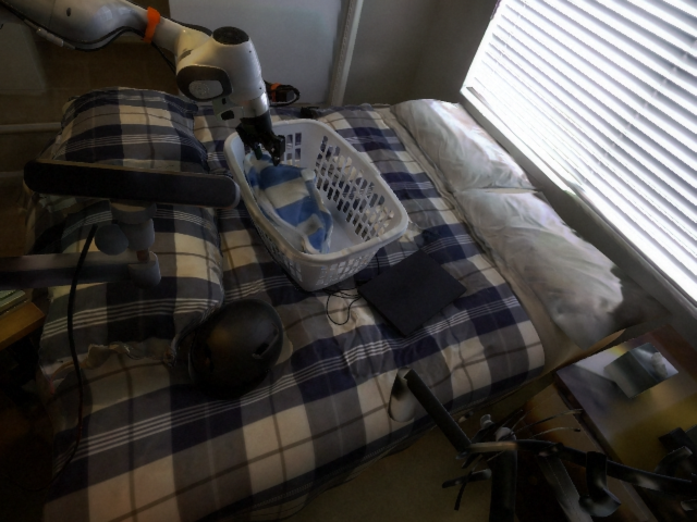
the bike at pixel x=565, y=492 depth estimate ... 74 cm
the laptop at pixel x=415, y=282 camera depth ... 140 cm
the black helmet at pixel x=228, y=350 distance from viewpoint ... 97 cm
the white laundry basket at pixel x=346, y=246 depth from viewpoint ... 145 cm
